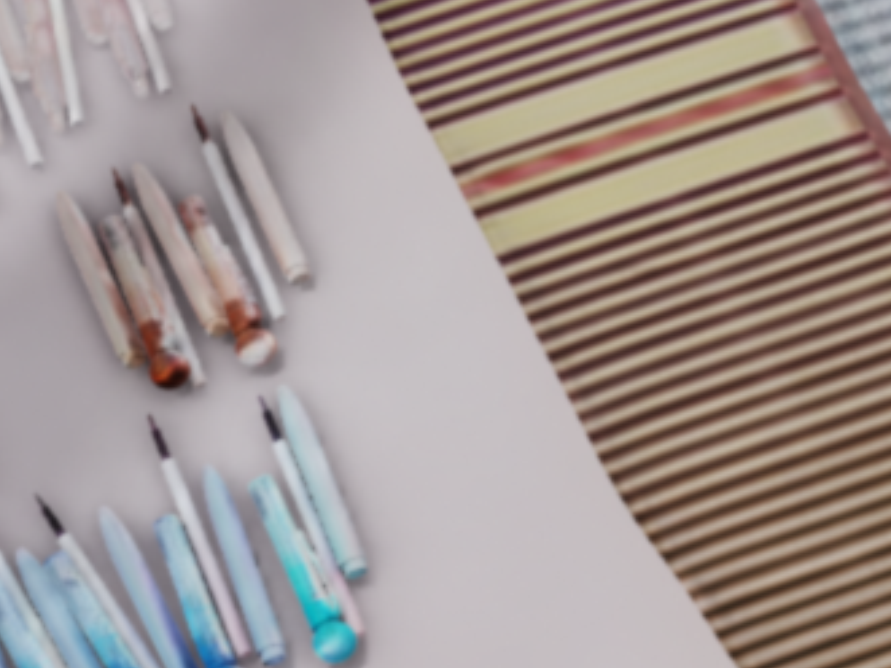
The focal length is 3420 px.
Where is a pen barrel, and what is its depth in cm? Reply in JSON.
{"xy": [103, 281], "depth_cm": 141.1}
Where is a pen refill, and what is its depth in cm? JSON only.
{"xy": [329, 564], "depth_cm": 134.7}
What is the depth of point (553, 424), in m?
1.39
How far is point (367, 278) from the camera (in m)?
1.43
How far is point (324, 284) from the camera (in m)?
1.43
